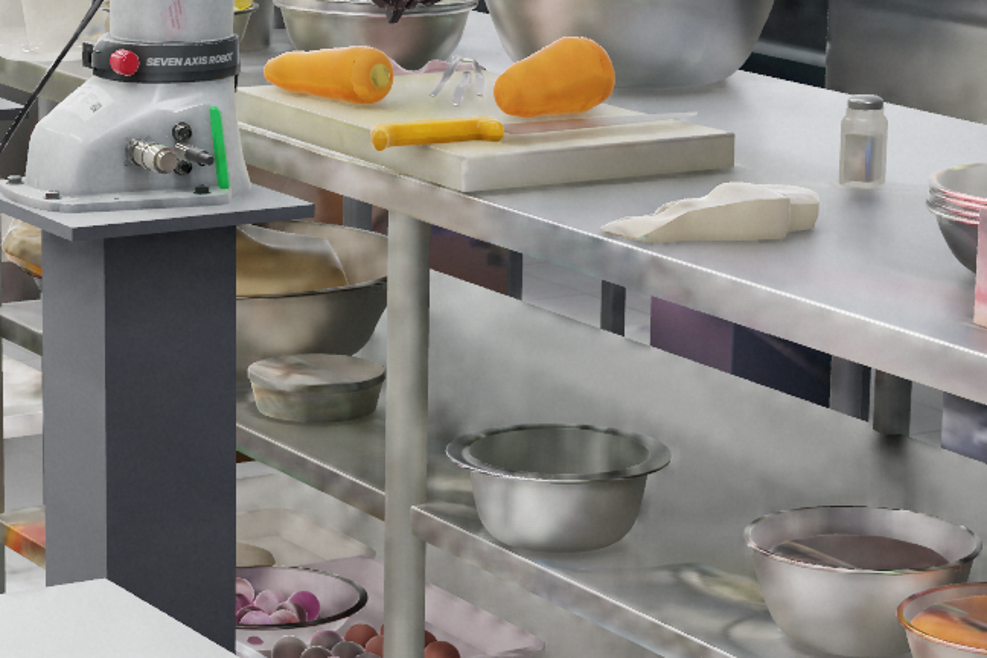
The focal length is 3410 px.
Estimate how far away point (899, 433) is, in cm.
362.5
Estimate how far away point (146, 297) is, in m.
3.001
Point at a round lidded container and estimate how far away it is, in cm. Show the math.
Location: (303, 378)
Edge pixels: (248, 373), (385, 373)
Size in pixels = 385 − 248 = 137 px
Real size ≈ 14.7 cm
Distance from the camera = focal length × real size / size in pixels = 3410 × 14.7 / 137 = 365.9 cm
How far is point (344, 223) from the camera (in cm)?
506.7
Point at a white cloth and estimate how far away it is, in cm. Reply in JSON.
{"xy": [736, 215], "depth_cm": 289.3}
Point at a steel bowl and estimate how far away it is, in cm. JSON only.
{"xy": [523, 485], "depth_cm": 313.9}
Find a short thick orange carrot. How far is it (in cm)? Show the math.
Location: (564, 66)
Edge pixels: (495, 82), (604, 71)
Size in pixels = √((604 − 495)² + (82 − 71)²) = 110 px
Real size ≈ 10.8 cm
Distance from the camera = focal length × real size / size in pixels = 3410 × 10.8 / 110 = 334.8 cm
